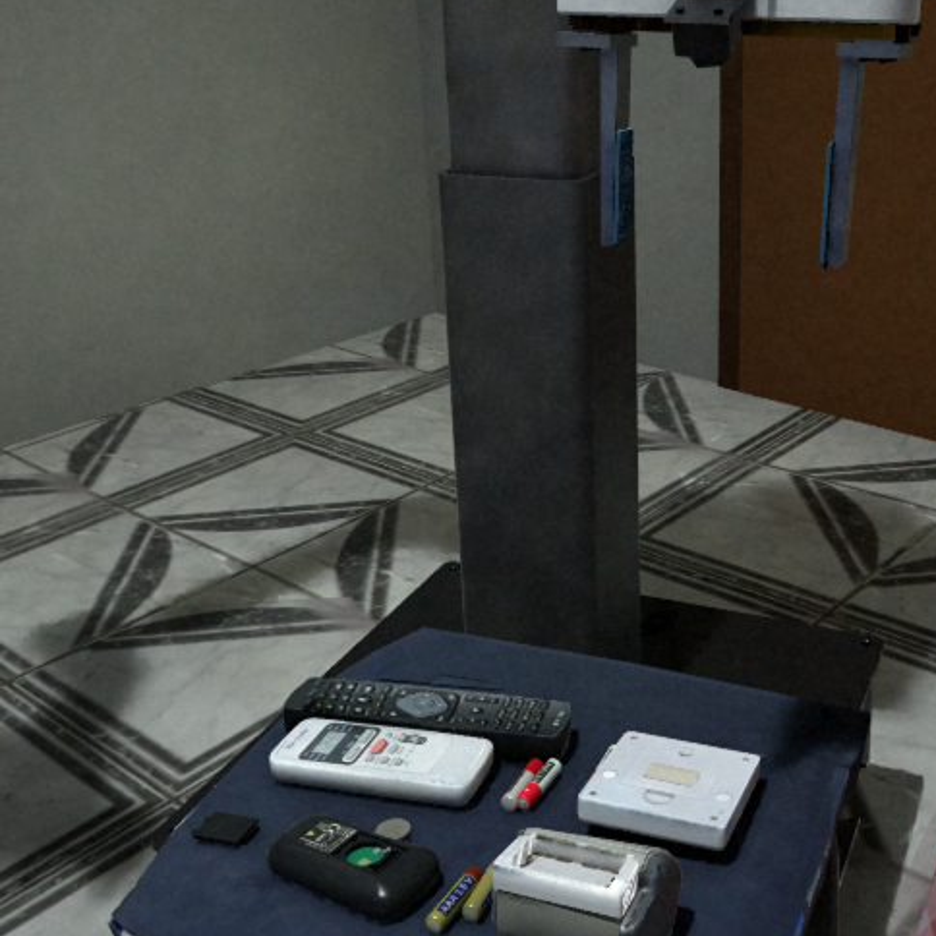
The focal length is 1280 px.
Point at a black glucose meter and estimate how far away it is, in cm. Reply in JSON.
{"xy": [314, 853], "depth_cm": 67.4}
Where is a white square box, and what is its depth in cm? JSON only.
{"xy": [668, 809], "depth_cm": 69.4}
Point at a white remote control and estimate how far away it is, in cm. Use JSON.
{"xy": [318, 747], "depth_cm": 77.6}
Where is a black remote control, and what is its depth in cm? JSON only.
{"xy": [347, 701], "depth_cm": 82.5}
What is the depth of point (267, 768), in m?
0.792
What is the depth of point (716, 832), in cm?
67.8
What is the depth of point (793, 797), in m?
0.746
